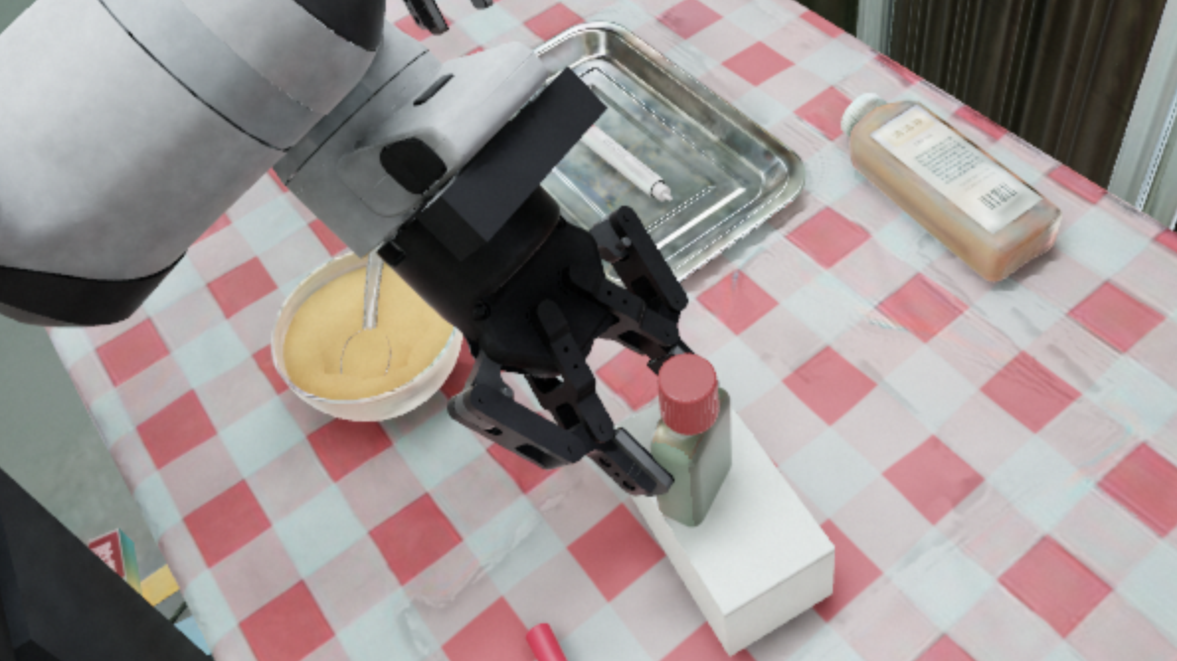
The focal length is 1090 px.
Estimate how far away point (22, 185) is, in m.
0.35
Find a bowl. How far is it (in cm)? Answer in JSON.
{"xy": [418, 384], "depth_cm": 62.4}
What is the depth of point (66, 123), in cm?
34.8
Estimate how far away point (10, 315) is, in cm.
37.2
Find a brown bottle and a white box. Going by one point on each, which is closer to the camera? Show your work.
Brown bottle: at (946, 204), depth ≈ 68.5 cm
White box: at (746, 592), depth ≈ 51.5 cm
Compare the depths: 51.5 < 68.5
Closer to the camera: white box
